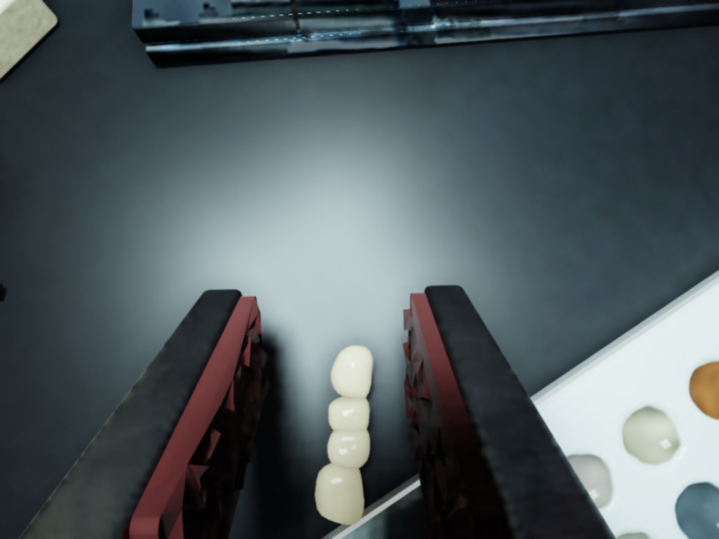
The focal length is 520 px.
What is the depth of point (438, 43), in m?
0.10
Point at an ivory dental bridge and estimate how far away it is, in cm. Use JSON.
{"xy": [334, 502], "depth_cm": 8.4}
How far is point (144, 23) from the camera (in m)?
0.09
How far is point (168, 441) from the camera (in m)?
0.04
